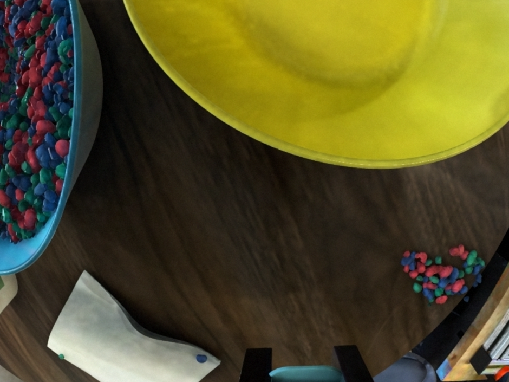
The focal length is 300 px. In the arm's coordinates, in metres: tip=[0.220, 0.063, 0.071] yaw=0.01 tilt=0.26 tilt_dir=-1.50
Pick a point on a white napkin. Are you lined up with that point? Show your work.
White napkin: at (82, 322)
Going straight down, the gripper lands at: (285, 236)
Gap right in the picture: about -0.154 m
Gap up in the picture: about -0.077 m
Picture right, in the arm's axes = (cos(yaw), sin(yaw)) = (cos(0.01), sin(0.01)) = (1.000, 0.010)
Picture up, in the arm's axes = (-sin(yaw), cos(yaw)) = (-0.010, 1.000)
Move = gap right * picture right + gap up * picture up = -0.154 * (1.000, 0.010) + (-0.077) * (-0.010, 1.000) = (-0.153, -0.079) m
Target = tip + move = (0.220, 0.063) + (-0.153, -0.079) = (0.067, -0.016) m
Distance to move = sqrt((-0.153)^2 + (-0.079)^2) = 0.172 m
Lined up (within 0.02 m)? 0.172 >= 0.02, so no
